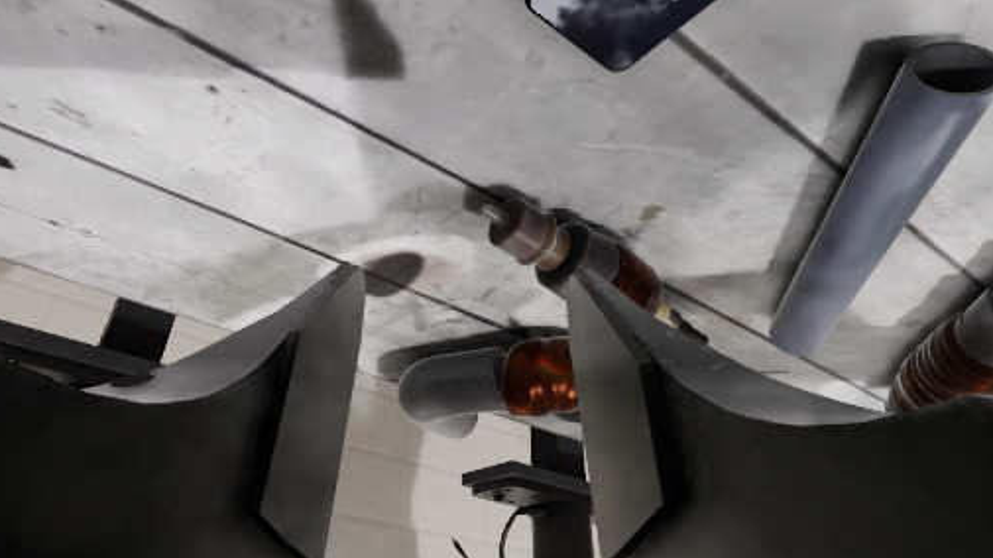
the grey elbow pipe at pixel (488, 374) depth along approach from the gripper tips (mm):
59
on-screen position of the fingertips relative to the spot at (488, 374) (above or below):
above
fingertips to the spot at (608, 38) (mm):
78
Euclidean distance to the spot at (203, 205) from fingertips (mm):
162
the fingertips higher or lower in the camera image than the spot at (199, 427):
higher
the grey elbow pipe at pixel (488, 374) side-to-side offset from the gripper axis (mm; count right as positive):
23
